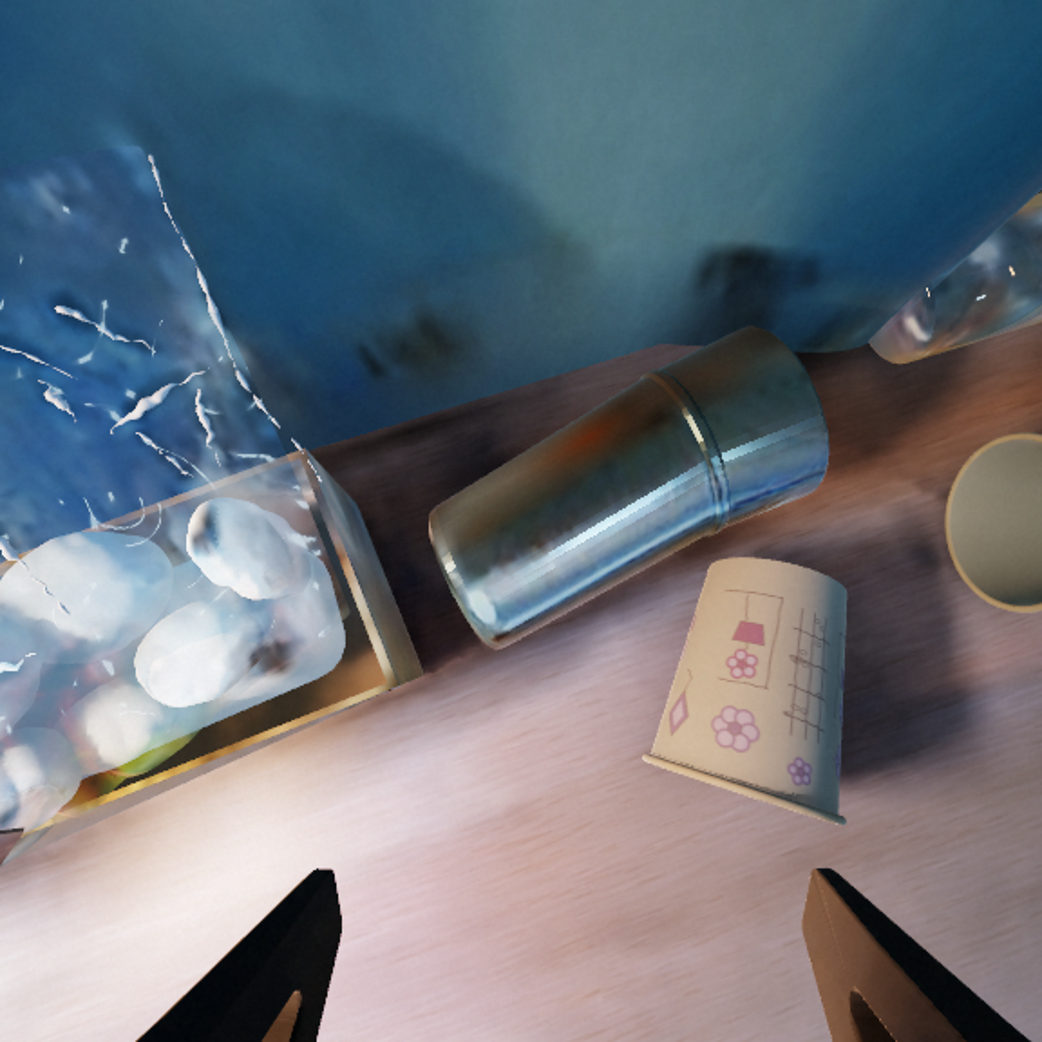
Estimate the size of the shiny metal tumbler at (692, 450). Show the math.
Physical size ≈ 11.3 cm
Endpoints: (533, 527), (815, 391)
Size in the image = √((815 - 533)² + (527 - 391)²) = 313 px
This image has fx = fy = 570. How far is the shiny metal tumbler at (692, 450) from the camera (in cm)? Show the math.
Distance = focal length · physical size / size in the image = 570 · 11.3 / 313 = 20.6 cm
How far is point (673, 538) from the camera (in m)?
0.222
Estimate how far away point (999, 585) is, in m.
0.253
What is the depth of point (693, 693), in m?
0.210
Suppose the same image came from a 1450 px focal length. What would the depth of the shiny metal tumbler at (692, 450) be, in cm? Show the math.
Distance = focal length · physical size / size in the image = 1450 · 11.3 / 313 = 52.3 cm
